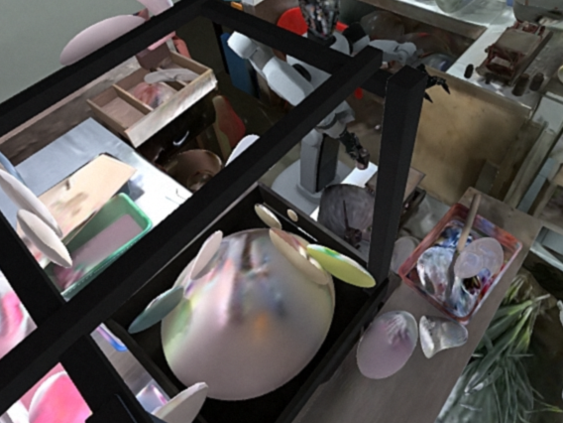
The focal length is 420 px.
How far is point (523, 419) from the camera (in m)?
1.25
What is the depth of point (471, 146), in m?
2.33
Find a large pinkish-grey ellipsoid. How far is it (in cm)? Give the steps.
Pixel: (278, 317)
Opposite edges: (183, 384), (309, 243)
Size in the image = sqrt((309 - 183)^2 + (384 - 243)^2) = 189 px
True size ≈ 48.4 cm
Depth = focal length * true size / size in the image = 420 * 48.4 / 189 = 107.6 cm
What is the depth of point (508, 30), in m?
2.22
